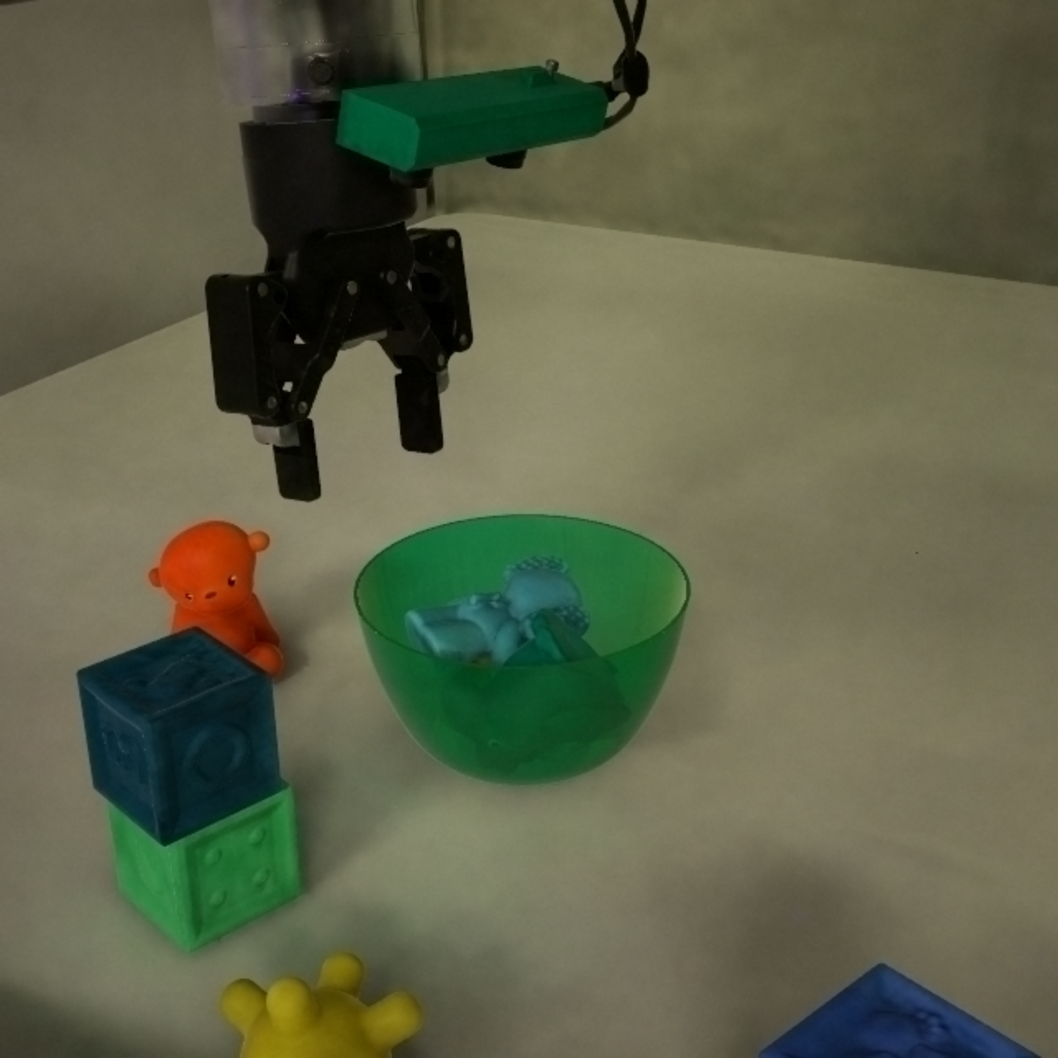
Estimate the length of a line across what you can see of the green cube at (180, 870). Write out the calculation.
True size ~ 7.6 cm
Edges: (117, 878), (298, 858)
Apparent size = sqrt((298 - 117)**2 + (878 - 858)**2) = 182 px
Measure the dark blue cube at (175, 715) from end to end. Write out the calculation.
True size ~ 7.5 cm
Edges: (148, 643), (216, 821)
Apparent size = sqrt((216 - 148)**2 + (821 - 643)**2) = 191 px
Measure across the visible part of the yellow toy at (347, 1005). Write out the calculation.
True size ~ 6.9 cm
Edges: (219, 1005), (421, 1005)
Apparent size = 421 - 219 = 202 px
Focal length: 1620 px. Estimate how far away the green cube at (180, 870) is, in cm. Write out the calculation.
Distance = focal length * true size / apparent size = 1620 * 7.6 / 182 = 67.6 cm
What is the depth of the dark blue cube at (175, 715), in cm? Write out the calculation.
Distance = focal length * true size / apparent size = 1620 * 7.5 / 191 = 63.6 cm
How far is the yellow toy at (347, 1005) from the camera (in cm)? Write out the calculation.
Distance = focal length * true size / apparent size = 1620 * 6.9 / 202 = 55.3 cm
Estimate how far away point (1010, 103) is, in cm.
138.6
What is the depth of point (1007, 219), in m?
1.425
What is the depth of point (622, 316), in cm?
135.9
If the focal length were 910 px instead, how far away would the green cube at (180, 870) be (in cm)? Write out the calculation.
Distance = focal length * true size / apparent size = 910 * 7.6 / 182 = 38.0 cm
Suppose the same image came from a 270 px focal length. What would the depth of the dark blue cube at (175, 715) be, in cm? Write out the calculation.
Distance = focal length * true size / apparent size = 270 * 7.5 / 191 = 10.6 cm
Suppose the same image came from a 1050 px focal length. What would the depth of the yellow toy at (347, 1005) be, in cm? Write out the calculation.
Distance = focal length * true size / apparent size = 1050 * 6.9 / 202 = 35.9 cm
